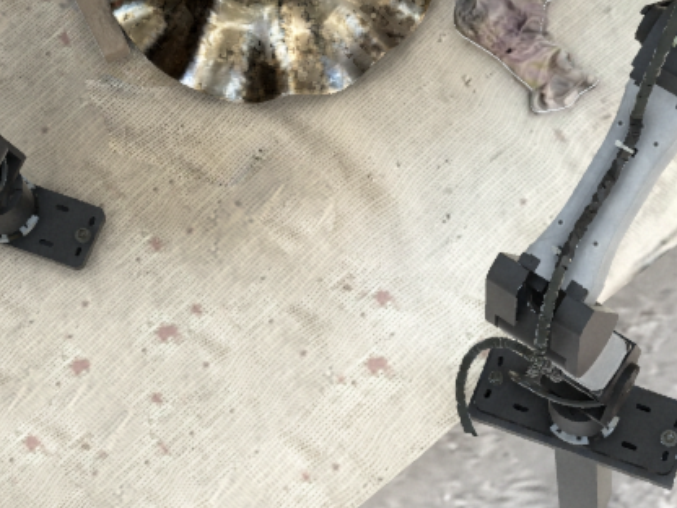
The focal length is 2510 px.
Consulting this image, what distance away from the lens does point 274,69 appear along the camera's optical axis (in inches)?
100.89

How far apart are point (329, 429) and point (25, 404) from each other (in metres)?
0.306

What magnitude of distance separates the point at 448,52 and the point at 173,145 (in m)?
0.299

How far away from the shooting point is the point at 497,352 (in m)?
2.451

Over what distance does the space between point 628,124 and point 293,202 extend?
2.116ft

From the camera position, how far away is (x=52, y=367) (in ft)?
8.250

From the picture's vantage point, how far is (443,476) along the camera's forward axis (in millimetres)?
2799

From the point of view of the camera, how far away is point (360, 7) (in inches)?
101.17

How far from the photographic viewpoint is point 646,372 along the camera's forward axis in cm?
279.8

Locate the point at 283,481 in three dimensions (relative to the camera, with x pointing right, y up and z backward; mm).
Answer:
(-54, -223, -2470)

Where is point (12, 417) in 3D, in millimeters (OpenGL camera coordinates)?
(-326, -164, -2500)

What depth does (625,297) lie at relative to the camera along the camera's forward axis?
2824 millimetres

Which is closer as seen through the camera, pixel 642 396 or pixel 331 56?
pixel 642 396

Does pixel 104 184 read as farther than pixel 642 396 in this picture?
Yes

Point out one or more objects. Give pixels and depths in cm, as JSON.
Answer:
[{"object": "crumpled rag cloth", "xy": [506, 21], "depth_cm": 258.6}]

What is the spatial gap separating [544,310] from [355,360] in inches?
21.16

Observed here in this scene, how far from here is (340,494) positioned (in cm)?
248.3
